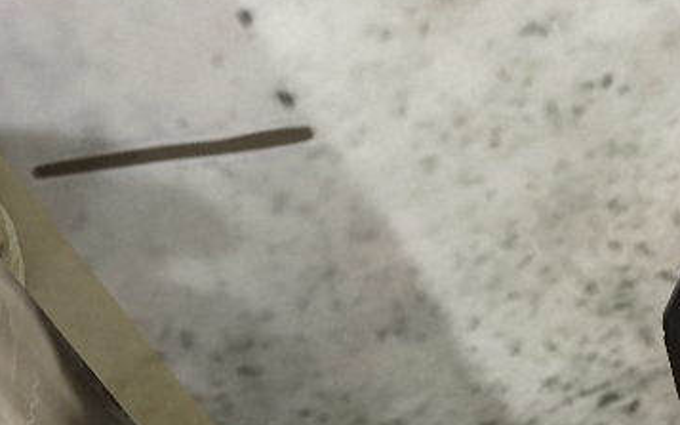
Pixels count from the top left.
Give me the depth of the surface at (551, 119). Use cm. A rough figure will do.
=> 24 cm
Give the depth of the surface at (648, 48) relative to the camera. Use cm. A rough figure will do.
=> 23 cm
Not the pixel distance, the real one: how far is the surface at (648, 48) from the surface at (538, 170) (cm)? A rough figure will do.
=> 4 cm
